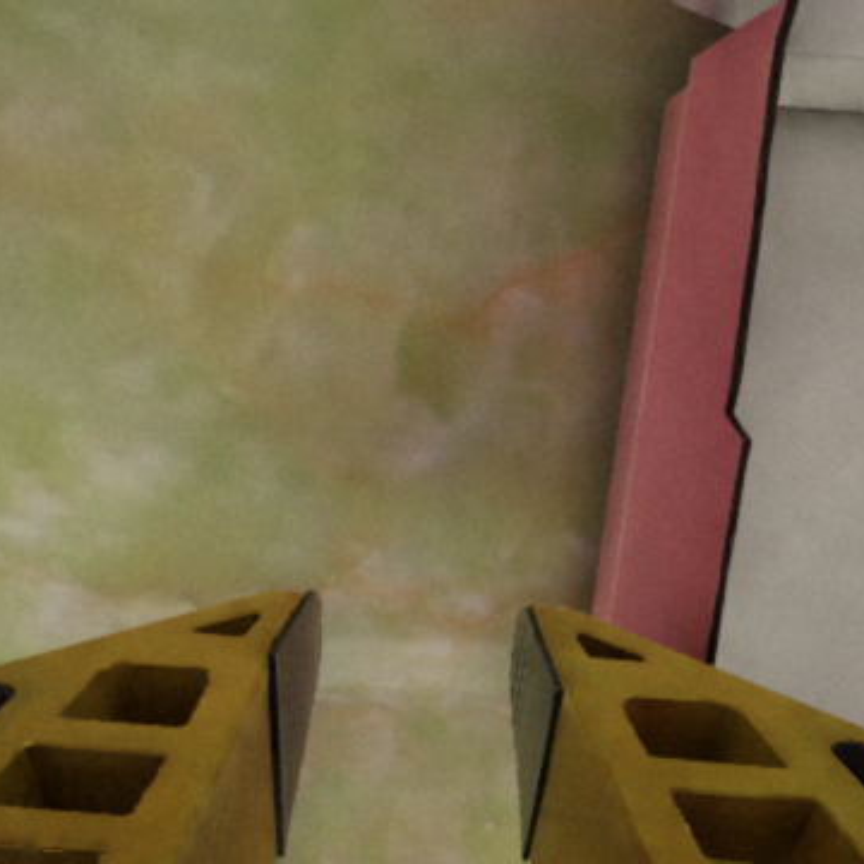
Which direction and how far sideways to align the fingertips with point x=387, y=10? 0.9 centimetres left
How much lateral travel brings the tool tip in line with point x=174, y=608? 5.1 centimetres left
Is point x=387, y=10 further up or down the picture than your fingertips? up
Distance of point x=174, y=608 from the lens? 15.3 centimetres
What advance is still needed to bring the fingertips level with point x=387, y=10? 7.5 centimetres
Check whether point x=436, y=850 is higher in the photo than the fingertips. no
